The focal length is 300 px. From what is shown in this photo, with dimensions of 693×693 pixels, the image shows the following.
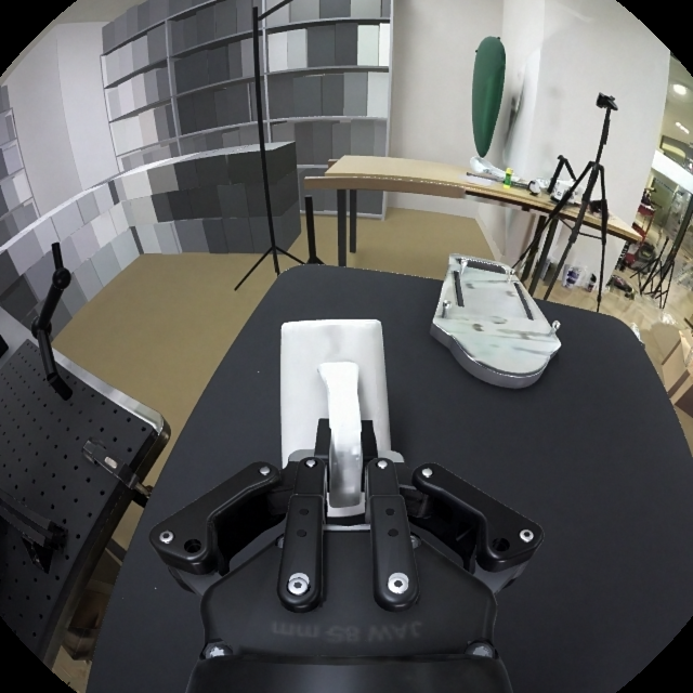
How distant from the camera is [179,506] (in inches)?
8.65

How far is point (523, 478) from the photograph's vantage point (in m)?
0.240

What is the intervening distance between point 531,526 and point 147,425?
353mm

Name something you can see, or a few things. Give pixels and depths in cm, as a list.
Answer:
- slotted plate (505, 348): 33.4 cm

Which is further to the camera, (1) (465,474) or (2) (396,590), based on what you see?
(1) (465,474)

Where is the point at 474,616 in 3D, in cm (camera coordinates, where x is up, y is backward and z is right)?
(-6.9, -5.1, 3.3)

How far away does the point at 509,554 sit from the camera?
6.6 centimetres

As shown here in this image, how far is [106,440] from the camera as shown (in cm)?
26.1

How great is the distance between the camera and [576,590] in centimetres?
14.9

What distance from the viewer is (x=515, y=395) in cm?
31.0

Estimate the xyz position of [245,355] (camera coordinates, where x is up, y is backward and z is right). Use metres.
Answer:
(-0.011, -0.354, -0.123)

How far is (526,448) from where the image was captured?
26.2 cm

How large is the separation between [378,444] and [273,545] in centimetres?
11.7

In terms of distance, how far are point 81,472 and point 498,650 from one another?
440 millimetres

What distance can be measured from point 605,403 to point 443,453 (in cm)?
25.5

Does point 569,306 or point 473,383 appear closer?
point 473,383

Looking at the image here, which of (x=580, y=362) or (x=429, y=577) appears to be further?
(x=580, y=362)

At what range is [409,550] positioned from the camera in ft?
0.231
